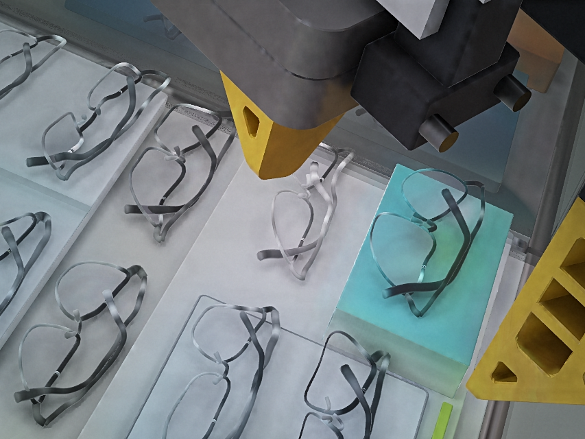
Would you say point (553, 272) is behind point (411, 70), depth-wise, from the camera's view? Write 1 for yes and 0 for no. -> 1
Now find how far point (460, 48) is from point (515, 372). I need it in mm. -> 103
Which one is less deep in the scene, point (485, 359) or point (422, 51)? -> point (422, 51)
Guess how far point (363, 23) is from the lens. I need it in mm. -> 281
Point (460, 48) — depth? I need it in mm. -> 277
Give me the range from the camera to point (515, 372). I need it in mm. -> 362
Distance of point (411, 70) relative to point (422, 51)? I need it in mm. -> 3
